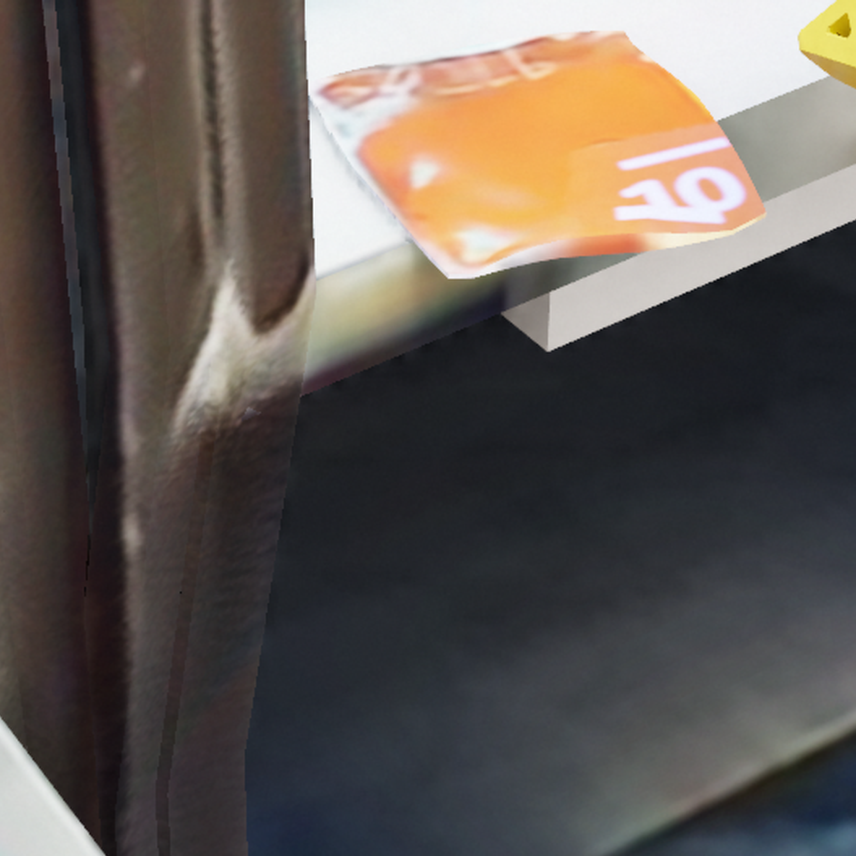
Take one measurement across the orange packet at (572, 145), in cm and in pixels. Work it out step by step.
True size ≈ 7.2 cm
Opposite edges: (358, 178), (718, 124)
Apparent size = √((718 - 358)² + (178 - 124)²) = 364 px
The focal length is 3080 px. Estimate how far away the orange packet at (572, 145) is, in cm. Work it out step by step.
Distance from the camera = focal length × true size / apparent size = 3080 × 7.2 / 364 = 60.9 cm
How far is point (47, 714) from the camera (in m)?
0.595
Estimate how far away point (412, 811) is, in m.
0.894
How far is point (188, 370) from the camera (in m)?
0.555
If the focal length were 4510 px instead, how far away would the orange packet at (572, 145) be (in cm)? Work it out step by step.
Distance from the camera = focal length × true size / apparent size = 4510 × 7.2 / 364 = 89.2 cm
